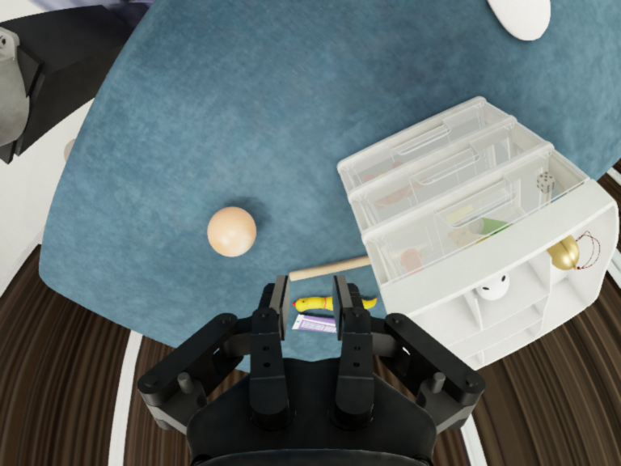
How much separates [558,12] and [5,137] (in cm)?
71.6

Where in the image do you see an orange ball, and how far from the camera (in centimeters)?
(228, 232), 33.3 centimeters

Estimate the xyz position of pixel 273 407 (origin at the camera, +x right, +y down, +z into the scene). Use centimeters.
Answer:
(-1.1, 5.2, 7.8)

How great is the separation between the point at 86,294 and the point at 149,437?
54.0 centimetres

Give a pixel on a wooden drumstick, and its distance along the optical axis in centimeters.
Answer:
(323,271), 46.5 centimeters

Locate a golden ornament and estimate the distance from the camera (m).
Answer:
[563, 256], 0.173 m

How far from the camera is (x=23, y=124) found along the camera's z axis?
0.233m

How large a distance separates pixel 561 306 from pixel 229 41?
45.1 cm

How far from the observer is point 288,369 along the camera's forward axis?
0.104 meters

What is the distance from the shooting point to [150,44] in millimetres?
228

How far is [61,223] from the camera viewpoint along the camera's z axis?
35.3cm

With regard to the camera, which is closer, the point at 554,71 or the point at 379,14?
the point at 379,14

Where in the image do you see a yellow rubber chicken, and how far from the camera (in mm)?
(319, 302), 518 mm

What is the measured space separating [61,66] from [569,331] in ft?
3.864

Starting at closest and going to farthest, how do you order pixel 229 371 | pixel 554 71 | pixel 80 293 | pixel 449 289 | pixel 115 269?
pixel 229 371, pixel 449 289, pixel 554 71, pixel 115 269, pixel 80 293

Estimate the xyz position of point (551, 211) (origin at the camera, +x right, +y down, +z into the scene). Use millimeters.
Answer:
(181, -16, 172)

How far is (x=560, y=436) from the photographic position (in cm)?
41.4

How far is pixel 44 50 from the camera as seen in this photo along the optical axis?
0.221m

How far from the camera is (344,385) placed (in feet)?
0.284

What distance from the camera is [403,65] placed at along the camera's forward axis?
0.904ft

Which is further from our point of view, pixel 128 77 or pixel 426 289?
pixel 128 77
